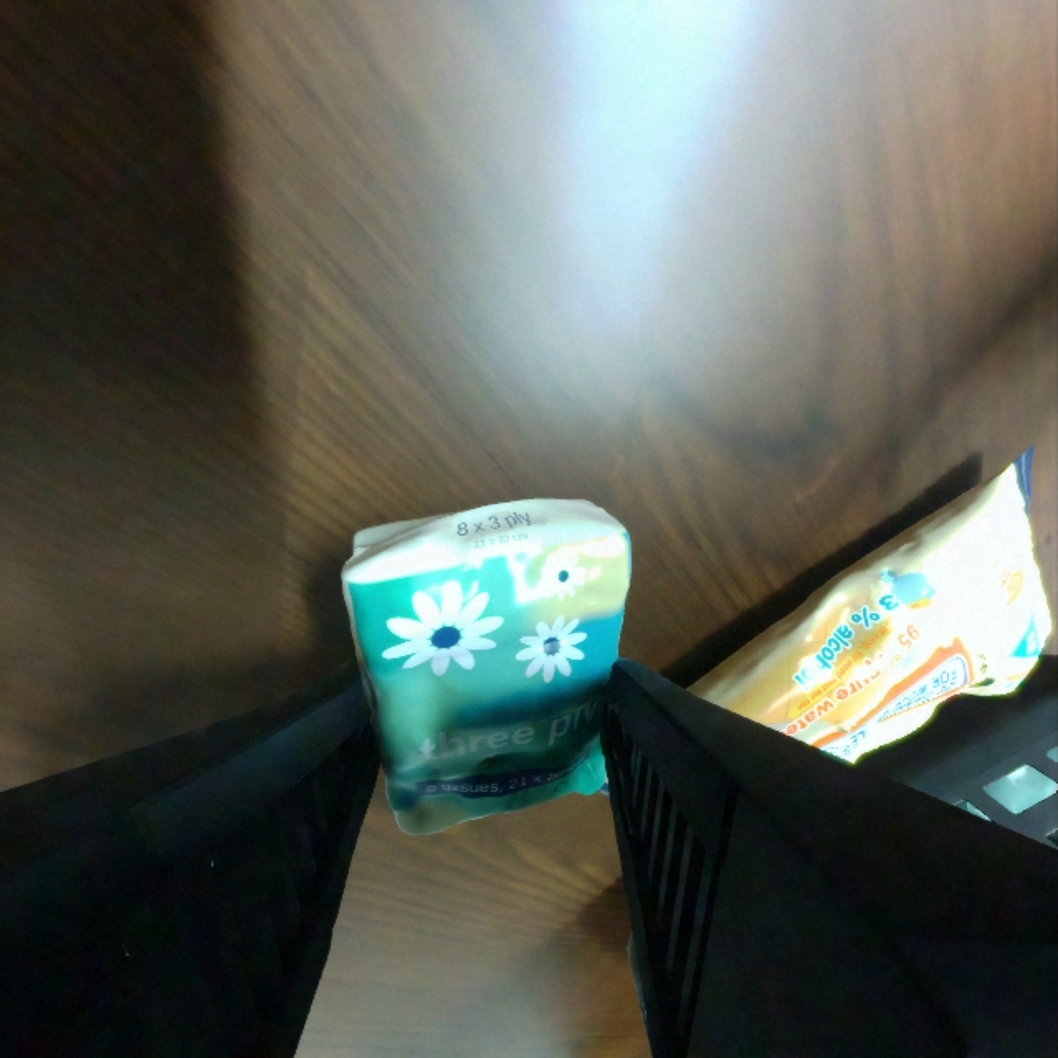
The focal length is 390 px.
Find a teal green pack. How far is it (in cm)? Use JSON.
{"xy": [437, 604], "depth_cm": 6.0}
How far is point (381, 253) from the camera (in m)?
0.088
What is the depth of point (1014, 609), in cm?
15.7
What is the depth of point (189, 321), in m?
0.085
